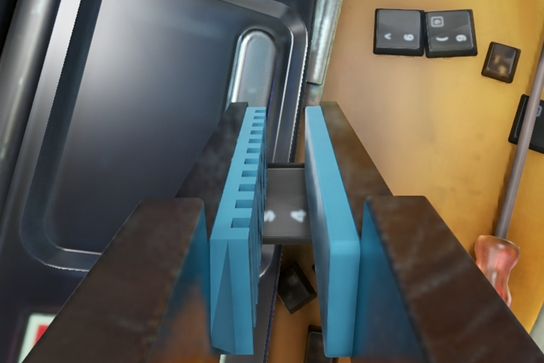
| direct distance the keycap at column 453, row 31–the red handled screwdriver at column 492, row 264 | 7.9 centimeters |
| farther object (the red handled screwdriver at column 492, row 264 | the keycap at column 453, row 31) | The keycap |
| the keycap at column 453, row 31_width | 1.8 centimeters |
